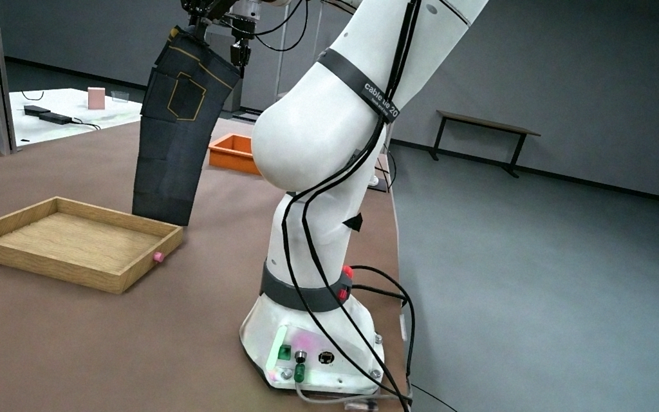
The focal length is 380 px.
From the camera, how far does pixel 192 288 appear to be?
28.12 inches

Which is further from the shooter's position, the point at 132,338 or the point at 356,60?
the point at 132,338

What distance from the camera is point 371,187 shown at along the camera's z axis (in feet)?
4.970

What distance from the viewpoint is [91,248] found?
76.3 cm

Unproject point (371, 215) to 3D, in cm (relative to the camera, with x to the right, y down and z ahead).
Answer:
(13.8, 3.3, 124.5)

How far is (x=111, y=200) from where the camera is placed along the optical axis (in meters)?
0.986

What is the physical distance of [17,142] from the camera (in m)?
1.265

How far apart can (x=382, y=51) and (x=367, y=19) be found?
0.120 feet

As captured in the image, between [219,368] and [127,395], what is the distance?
0.390ft

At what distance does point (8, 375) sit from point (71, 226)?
41.2 centimetres

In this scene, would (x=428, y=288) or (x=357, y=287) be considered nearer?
(x=357, y=287)

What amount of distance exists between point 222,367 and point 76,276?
32.0 centimetres

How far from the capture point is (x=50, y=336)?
548mm

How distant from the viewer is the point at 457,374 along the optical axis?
5.507 ft

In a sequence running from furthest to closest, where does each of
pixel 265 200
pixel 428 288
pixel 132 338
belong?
pixel 428 288
pixel 265 200
pixel 132 338

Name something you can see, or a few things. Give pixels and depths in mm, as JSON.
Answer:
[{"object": "box", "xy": [122, 252], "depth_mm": 772}, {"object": "denim trousers", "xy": [185, 138], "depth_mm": 802}, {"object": "adapter", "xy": [43, 116], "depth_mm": 1549}]

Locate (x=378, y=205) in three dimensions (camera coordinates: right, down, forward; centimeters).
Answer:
(17.6, -0.3, 136.0)

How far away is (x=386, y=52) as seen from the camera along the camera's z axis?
1.259 ft
